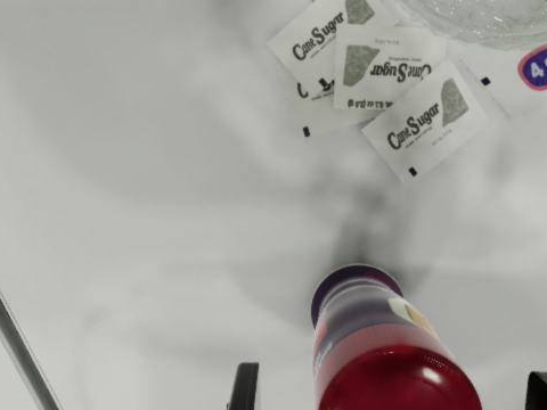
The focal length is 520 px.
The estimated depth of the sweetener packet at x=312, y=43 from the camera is 26 centimetres.
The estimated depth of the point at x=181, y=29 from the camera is 26 centimetres.
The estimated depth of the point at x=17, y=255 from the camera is 28 centimetres.
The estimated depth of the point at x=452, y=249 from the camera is 27 centimetres.
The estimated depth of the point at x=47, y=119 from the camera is 27 centimetres.
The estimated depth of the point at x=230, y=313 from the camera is 28 centimetres.
